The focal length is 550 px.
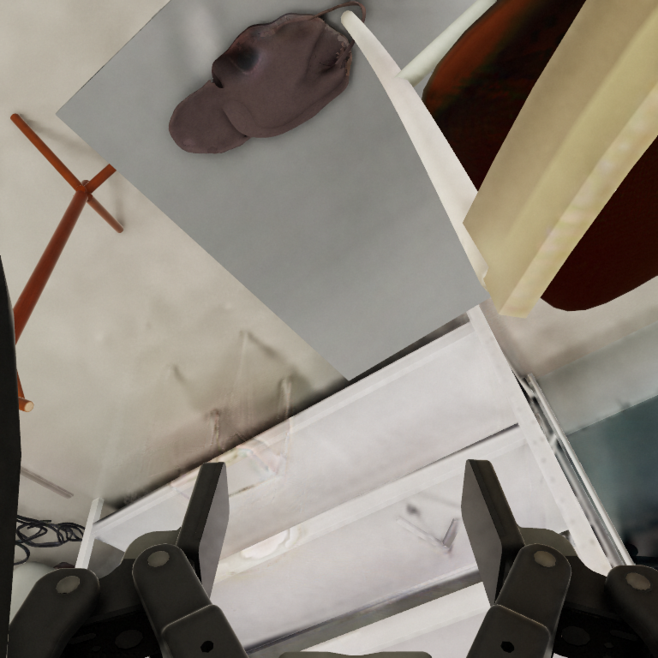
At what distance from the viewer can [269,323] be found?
6.774 feet

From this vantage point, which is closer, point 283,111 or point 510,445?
point 283,111

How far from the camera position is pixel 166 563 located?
12.5 centimetres

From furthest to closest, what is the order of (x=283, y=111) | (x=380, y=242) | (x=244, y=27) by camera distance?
(x=380, y=242) → (x=283, y=111) → (x=244, y=27)

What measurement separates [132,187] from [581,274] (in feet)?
4.734

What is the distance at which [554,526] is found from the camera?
1.906 meters

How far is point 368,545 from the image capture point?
1863 mm

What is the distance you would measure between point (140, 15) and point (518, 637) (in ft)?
5.338

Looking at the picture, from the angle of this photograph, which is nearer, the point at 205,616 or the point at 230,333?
the point at 205,616

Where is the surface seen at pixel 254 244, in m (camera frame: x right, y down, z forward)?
(-0.135, -0.152, 0.998)

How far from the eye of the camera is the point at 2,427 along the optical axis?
9.9 centimetres

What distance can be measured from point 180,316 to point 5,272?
1.881 ft

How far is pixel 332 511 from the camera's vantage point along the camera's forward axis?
5.883 ft

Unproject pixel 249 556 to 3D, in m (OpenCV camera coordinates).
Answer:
(-0.268, 0.768, 1.873)

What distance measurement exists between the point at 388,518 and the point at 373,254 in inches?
41.33

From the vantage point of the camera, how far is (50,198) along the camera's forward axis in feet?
5.495

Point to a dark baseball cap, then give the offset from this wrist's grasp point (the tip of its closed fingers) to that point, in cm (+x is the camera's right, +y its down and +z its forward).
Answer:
(281,97), offset (-7.5, -38.7, 63.7)

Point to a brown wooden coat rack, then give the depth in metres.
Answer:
[43, 272], 1.137 metres

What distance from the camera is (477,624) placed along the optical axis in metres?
1.415
